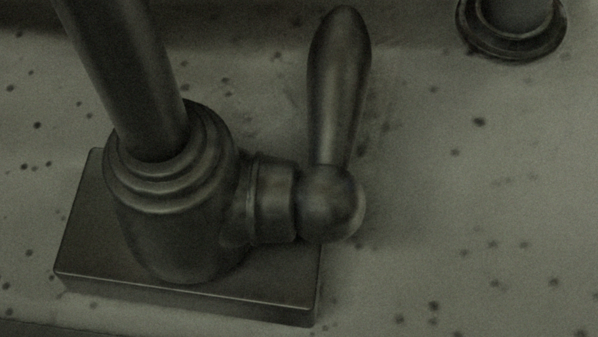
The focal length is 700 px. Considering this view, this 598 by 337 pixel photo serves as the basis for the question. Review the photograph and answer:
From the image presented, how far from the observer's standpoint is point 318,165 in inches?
8.39

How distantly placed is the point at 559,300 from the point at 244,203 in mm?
118

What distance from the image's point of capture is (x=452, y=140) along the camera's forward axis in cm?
27.4

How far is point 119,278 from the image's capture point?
233mm

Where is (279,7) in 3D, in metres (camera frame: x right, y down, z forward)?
(-0.009, -0.071, 0.307)

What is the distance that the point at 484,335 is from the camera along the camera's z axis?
23.9 cm

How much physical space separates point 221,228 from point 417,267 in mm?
81

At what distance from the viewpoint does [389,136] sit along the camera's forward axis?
0.904 ft

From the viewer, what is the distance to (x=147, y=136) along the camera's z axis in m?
0.173

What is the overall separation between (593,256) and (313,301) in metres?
0.103

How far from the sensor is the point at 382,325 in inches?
9.50

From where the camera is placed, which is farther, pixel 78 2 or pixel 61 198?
pixel 61 198

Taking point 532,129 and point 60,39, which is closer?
point 532,129

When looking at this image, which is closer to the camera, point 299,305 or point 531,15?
point 299,305

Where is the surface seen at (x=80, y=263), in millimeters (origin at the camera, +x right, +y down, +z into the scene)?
(-75, 32, 236)

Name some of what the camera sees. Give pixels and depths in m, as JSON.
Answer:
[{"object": "tap lever", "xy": [326, 185], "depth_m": 0.206}]

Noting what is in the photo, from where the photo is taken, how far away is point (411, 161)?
0.887 feet

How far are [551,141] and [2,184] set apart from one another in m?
0.214
